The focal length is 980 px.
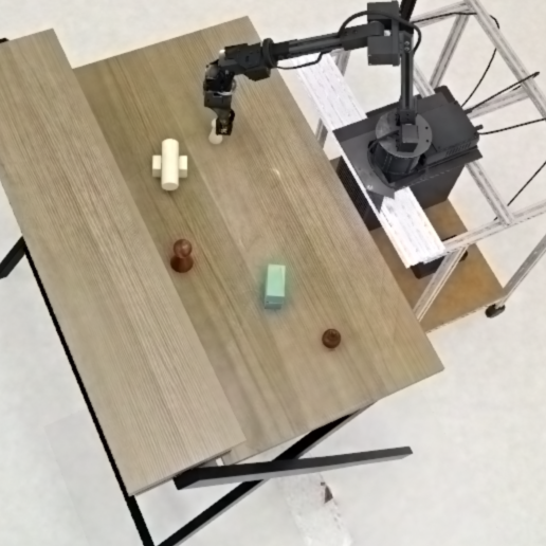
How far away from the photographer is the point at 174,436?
1.429 meters

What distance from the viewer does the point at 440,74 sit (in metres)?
2.266

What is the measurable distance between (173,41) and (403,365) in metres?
0.766

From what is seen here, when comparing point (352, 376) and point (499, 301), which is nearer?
point (352, 376)

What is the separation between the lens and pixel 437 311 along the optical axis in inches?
90.73

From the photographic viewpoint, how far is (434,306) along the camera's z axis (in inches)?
90.92

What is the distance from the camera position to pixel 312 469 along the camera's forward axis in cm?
182.4

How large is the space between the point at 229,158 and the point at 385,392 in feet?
1.677

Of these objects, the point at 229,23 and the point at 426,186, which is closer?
the point at 229,23

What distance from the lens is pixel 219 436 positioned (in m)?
1.436

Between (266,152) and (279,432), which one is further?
(266,152)

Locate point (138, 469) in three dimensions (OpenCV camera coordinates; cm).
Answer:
(-19.0, 27.6, 140.5)

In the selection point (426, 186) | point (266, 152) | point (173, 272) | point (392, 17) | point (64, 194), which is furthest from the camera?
point (426, 186)

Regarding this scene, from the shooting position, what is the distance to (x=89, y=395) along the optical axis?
1441mm

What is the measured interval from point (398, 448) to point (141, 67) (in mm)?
1050

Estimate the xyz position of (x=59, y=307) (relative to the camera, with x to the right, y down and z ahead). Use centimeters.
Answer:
(-32.1, 5.1, 149.1)

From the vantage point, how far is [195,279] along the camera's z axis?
5.502ft

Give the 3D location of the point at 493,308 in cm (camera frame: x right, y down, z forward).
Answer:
(55.2, 8.9, 243.3)

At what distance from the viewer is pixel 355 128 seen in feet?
6.037

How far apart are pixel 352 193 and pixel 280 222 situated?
1.966 ft

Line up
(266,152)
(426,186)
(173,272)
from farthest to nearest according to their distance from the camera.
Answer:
1. (426,186)
2. (266,152)
3. (173,272)

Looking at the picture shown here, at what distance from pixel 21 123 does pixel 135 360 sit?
455 mm

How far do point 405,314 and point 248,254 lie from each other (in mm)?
293
